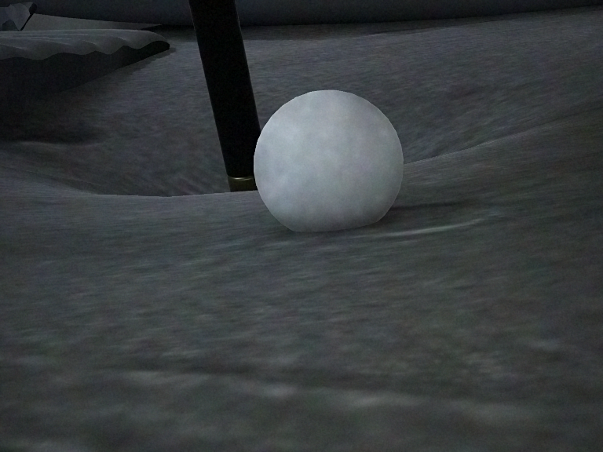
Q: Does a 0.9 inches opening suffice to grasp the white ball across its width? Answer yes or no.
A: no
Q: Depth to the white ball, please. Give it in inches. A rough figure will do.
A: 17 inches
